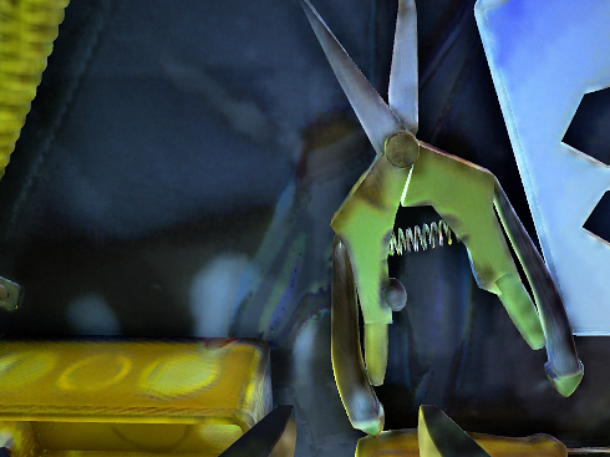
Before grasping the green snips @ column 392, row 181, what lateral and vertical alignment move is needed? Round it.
right 1 centimetre; up 5 centimetres
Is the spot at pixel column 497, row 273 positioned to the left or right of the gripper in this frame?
right
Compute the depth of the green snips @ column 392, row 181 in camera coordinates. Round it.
roughly 13 centimetres
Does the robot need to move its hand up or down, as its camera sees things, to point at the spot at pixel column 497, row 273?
up
